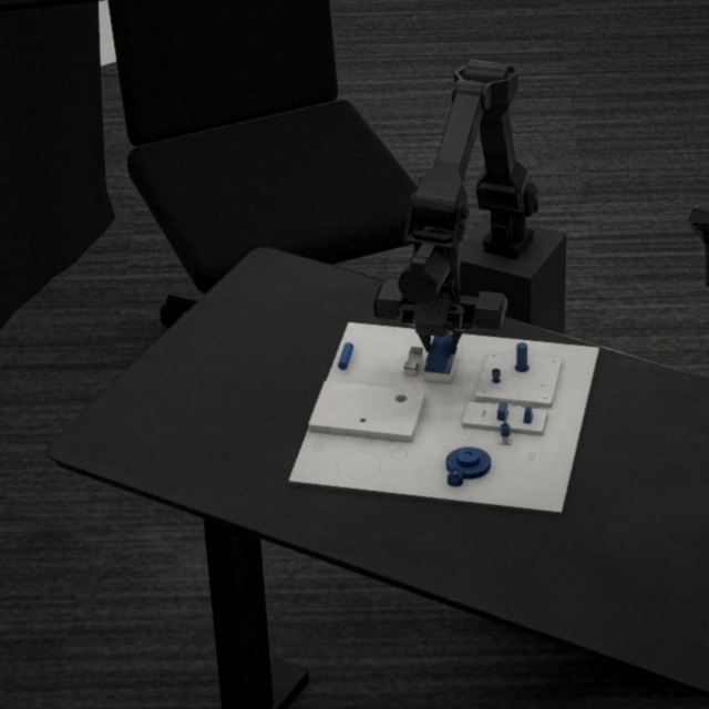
d(the large blue gear at (476, 460), the spot at (290, 429)) (metres) = 0.29
estimated depth of the large blue gear at (476, 460) (metres) = 3.23
the spot at (692, 314) distance from the spot at (386, 588) (metres) = 1.04
